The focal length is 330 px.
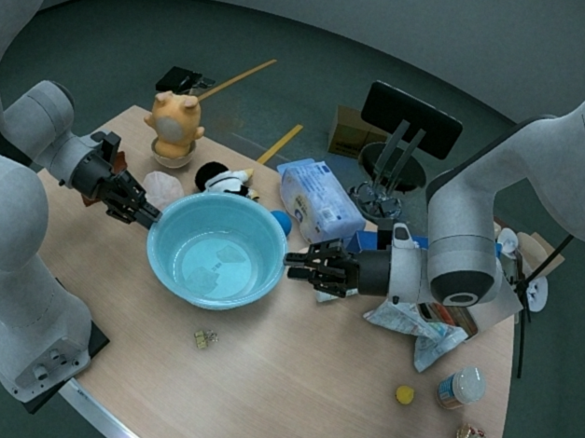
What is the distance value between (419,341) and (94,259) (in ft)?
2.168

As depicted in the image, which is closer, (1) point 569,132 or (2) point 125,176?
(1) point 569,132

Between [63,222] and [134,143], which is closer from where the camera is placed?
[63,222]

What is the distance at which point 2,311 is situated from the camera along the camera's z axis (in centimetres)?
26.8

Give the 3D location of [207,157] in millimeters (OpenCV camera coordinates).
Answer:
(-220, -163, 819)

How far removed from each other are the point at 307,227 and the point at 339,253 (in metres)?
0.223

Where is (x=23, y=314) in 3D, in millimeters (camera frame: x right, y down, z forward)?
(-335, 121, 296)

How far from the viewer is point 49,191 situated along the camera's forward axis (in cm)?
63.5

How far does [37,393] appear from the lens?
1.161 feet

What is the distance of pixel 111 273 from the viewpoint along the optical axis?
553mm

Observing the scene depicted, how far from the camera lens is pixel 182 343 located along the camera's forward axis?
1.659 feet

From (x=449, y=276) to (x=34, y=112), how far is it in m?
0.610

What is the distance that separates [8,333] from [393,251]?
588 millimetres

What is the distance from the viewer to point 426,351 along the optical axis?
56.6cm

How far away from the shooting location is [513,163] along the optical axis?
277 mm

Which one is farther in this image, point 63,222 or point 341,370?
point 63,222

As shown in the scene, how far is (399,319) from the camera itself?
595 mm
